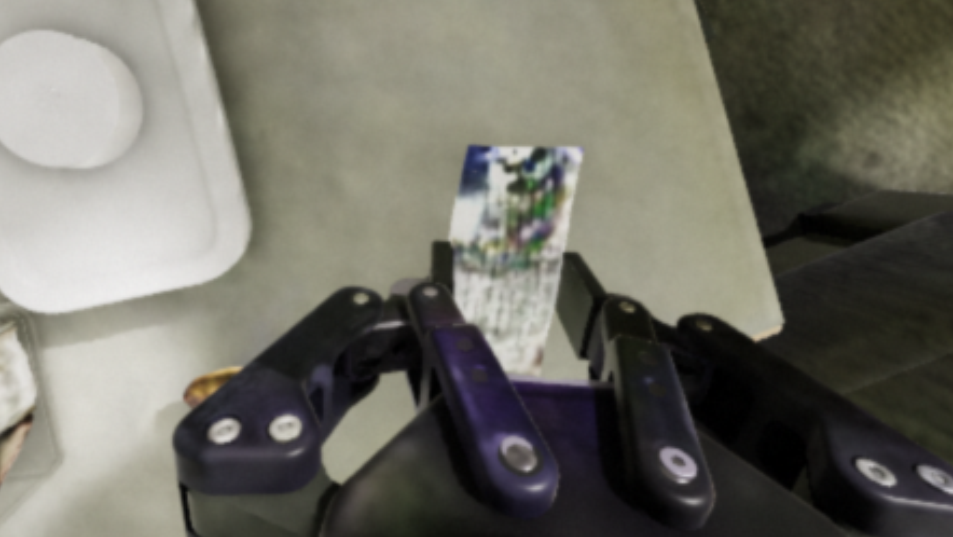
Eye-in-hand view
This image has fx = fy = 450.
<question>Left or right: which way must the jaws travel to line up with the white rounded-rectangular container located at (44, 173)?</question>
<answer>Left</answer>
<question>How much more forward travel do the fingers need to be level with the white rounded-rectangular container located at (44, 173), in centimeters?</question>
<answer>2 centimeters</answer>
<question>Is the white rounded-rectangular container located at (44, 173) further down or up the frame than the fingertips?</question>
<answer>Up</answer>
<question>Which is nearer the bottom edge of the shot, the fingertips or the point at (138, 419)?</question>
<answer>The point at (138, 419)</answer>
